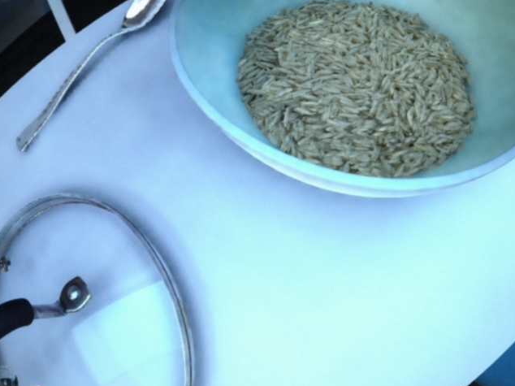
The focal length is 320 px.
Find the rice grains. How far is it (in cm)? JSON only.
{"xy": [355, 67], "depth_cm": 14.9}
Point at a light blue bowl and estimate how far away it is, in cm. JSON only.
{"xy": [499, 7], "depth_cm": 11.7}
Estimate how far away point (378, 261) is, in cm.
14.5
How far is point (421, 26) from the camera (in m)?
0.161
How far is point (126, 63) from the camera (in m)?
0.196
